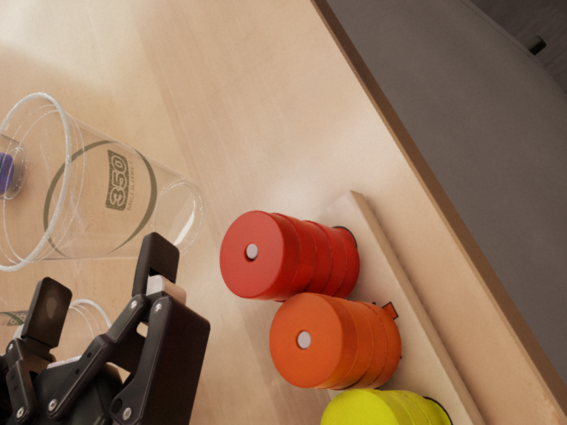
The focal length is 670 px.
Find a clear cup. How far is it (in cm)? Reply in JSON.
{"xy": [122, 192], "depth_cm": 34.5}
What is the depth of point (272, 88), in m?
0.378
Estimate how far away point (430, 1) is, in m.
0.669
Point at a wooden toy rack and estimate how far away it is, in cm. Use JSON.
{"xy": [421, 367], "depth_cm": 27.0}
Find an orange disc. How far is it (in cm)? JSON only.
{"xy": [376, 368], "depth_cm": 26.8}
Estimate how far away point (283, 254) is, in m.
0.266
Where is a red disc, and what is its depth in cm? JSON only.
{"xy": [273, 253], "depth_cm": 26.9}
